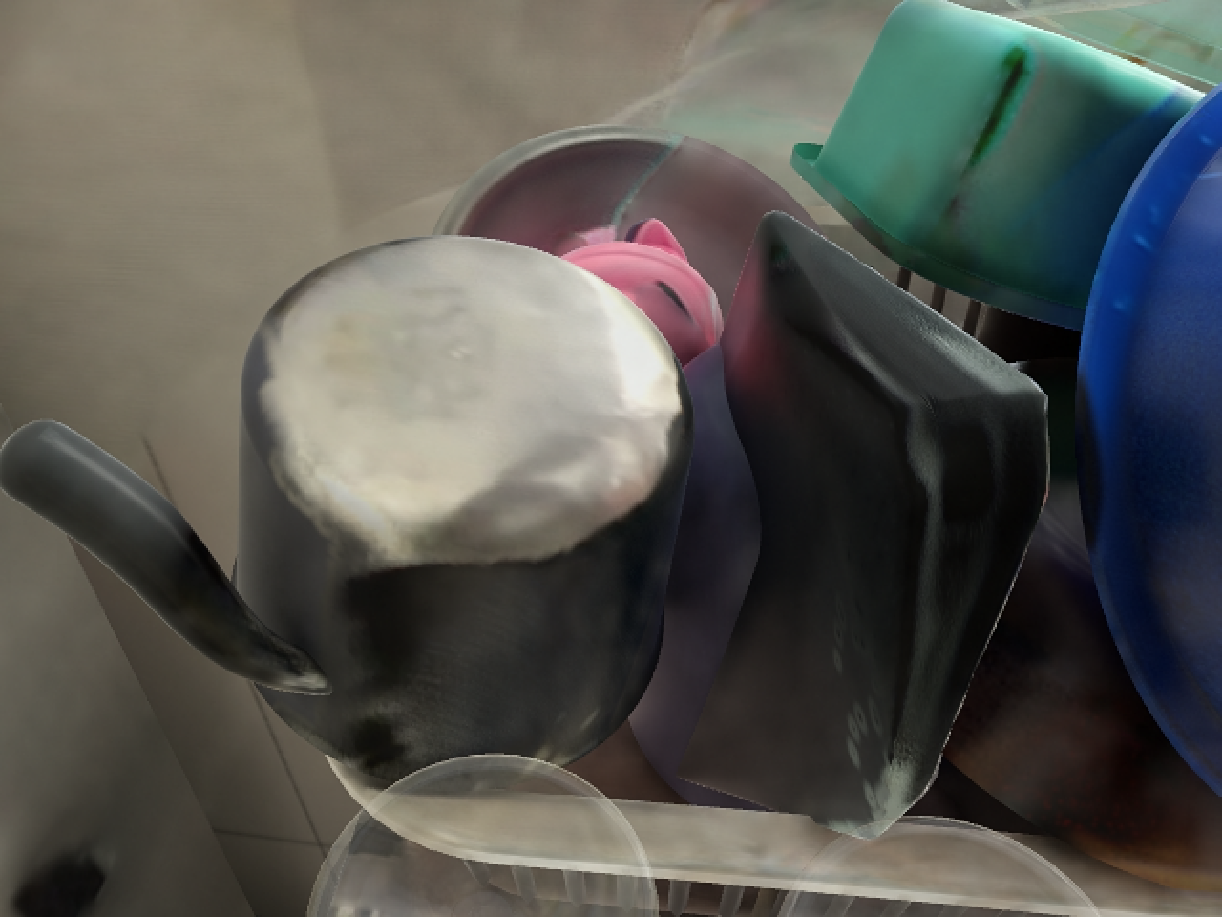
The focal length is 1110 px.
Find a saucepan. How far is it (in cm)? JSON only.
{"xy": [505, 480], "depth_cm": 24.1}
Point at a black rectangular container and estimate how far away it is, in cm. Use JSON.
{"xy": [829, 730], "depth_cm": 26.6}
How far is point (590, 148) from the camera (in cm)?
43.3
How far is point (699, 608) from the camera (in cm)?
33.0
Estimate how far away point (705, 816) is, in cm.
28.5
